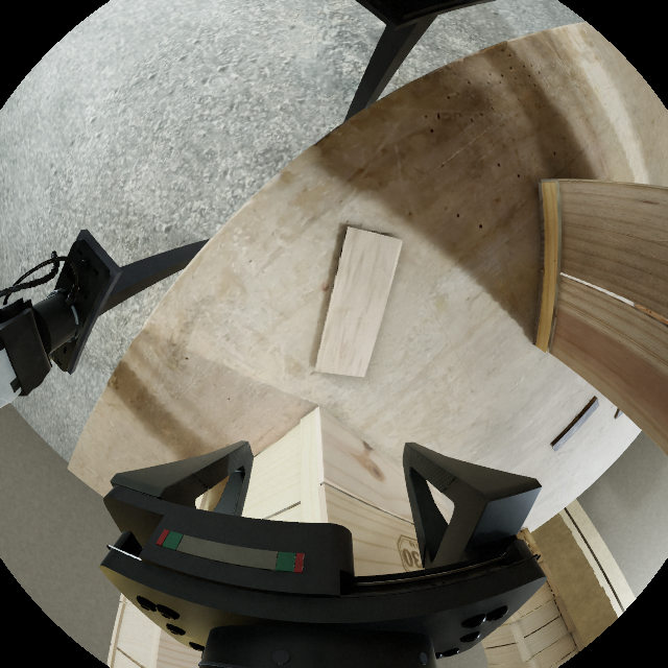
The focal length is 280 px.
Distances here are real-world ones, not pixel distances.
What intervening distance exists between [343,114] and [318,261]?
3.048 feet

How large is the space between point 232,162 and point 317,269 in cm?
88.0

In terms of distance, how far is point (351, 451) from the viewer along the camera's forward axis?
31.1 centimetres

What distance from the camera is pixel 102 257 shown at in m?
0.230

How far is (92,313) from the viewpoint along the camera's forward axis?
0.253 metres

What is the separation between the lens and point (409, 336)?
308 millimetres

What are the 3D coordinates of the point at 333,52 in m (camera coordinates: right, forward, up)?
(-0.002, 0.684, 1.103)

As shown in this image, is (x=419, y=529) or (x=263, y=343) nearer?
(x=419, y=529)

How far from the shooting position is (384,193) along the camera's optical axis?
24.2 cm

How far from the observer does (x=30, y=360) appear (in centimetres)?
14.6

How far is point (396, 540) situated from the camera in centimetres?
23.3

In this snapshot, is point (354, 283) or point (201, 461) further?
point (354, 283)

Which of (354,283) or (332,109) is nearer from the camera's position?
(354,283)

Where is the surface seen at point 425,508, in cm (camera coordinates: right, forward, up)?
(4.1, 10.2, -7.8)

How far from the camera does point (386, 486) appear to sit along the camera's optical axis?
312 millimetres

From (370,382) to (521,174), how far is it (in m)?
0.317

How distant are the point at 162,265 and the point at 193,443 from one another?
0.355 meters
